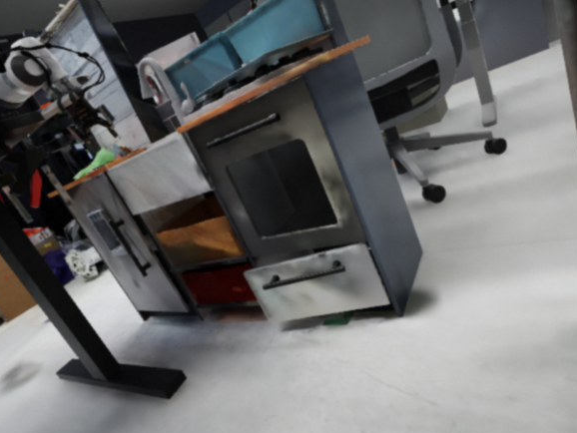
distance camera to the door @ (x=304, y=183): 0.795 m
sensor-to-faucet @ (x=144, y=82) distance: 1.096 m
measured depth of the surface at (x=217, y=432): 0.750 m
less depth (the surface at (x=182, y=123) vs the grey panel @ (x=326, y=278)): the grey panel @ (x=326, y=278)
